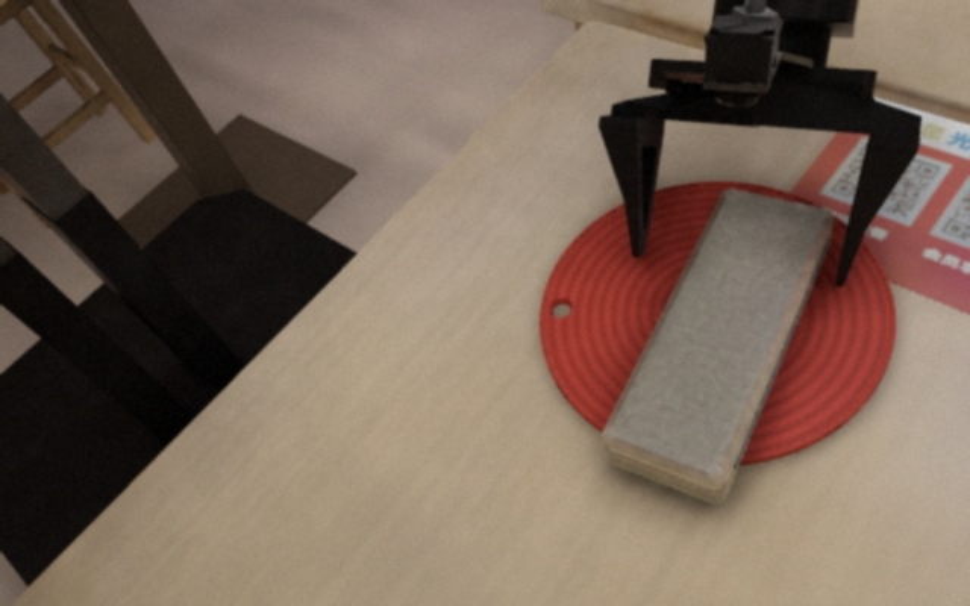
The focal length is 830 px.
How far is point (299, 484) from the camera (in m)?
0.435
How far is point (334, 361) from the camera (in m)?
0.477
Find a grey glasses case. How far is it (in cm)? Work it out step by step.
Pixel: (720, 312)
Edges: (662, 312), (781, 361)
Apparent size = sqrt((781 - 662)^2 + (361 - 312)^2) = 129 px
True size: about 6.0 cm
Depth = focal length * true size / apparent size = 830 * 6.0 / 129 = 38.6 cm
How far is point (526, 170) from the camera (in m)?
0.531
